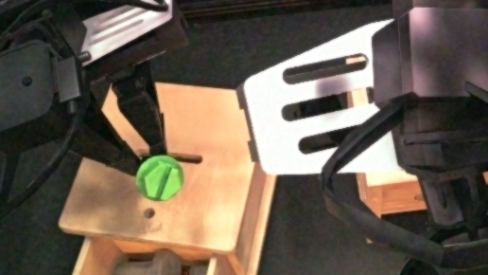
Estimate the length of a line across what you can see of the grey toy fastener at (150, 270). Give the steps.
Physical span: about 6.0 cm
Edges: (114, 270), (181, 270)
Span in pixels = 181 - 114 = 67 px
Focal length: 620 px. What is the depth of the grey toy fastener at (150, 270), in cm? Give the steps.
Distance = focal length * physical span / span in pixels = 620 * 6.0 / 67 = 55.5 cm
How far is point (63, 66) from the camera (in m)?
0.319
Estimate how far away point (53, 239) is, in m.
0.617
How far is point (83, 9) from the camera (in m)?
0.756
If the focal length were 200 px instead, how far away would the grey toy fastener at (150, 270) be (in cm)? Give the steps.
Distance = focal length * physical span / span in pixels = 200 * 6.0 / 67 = 17.9 cm
